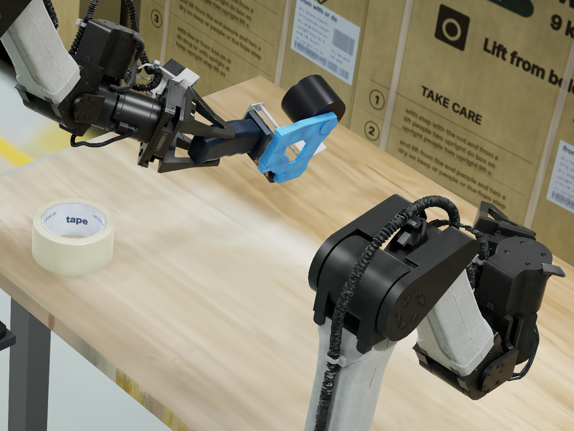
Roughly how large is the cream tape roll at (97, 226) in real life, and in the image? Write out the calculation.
Real size ≈ 10.0 cm
Edges: (32, 235), (113, 238)
Size in pixels = √((113 − 32)² + (238 − 235)²) = 81 px
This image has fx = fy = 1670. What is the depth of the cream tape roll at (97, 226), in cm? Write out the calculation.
Depth = focal length × real size / size in pixels = 1670 × 10.0 / 81 = 206.2 cm
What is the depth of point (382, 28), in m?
2.945
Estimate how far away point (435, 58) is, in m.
2.889
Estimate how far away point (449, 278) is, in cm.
145.5
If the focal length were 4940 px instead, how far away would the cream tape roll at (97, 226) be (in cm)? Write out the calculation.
Depth = focal length × real size / size in pixels = 4940 × 10.0 / 81 = 609.9 cm
